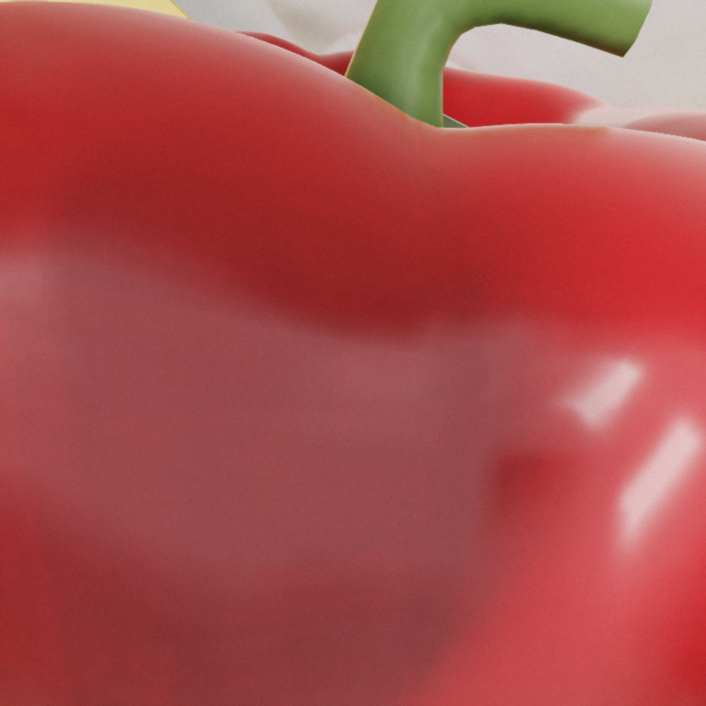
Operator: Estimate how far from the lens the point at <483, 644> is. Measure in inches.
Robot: Maybe 0.9in.
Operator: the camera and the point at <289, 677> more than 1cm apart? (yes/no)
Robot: yes
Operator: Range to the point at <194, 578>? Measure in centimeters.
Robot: It's 2.0cm away.
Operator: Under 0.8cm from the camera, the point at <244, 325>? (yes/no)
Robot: no
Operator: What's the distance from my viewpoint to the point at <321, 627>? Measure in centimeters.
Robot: 2.2cm from the camera.
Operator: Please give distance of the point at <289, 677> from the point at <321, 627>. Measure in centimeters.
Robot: That's roughly 0.2cm.
